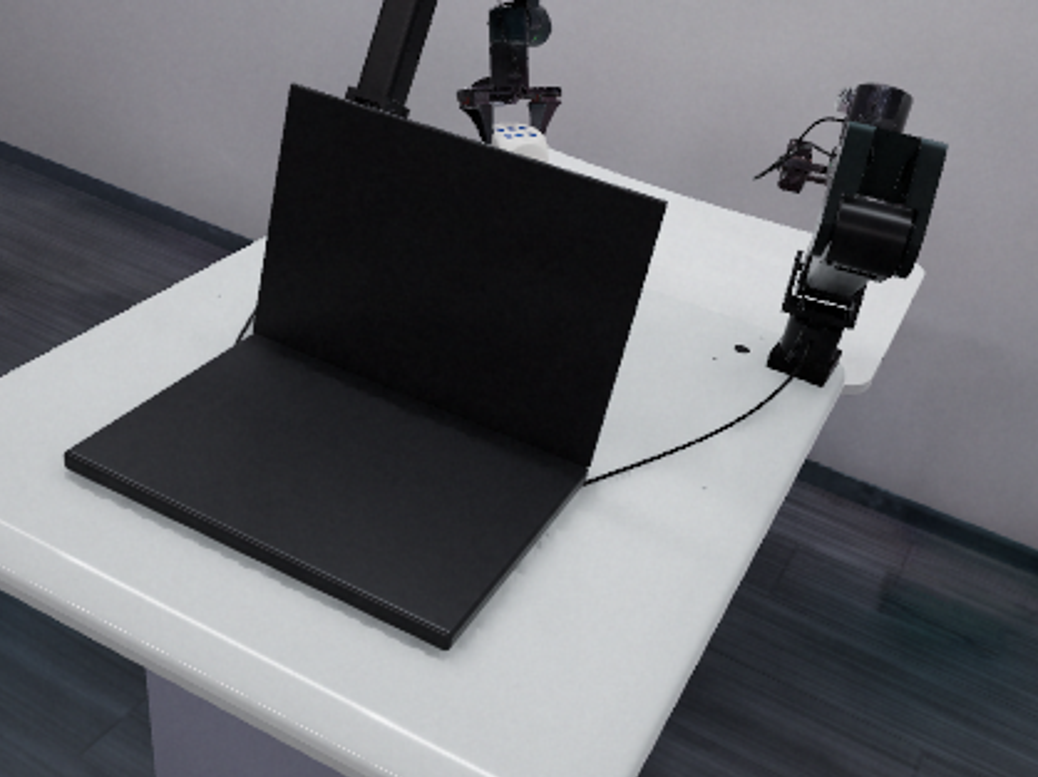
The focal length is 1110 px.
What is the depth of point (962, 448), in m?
2.17
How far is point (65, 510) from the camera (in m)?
0.91
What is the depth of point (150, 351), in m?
1.11
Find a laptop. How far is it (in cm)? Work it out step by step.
Pixel: (388, 395)
Opposite edges: (275, 568), (481, 141)
Apparent size = sqrt((481 - 275)^2 + (568 - 141)^2) = 474 px
Physical size: about 41.0 cm
Depth = focal length * physical size / apparent size = 1110 * 41.0 / 474 = 96.0 cm
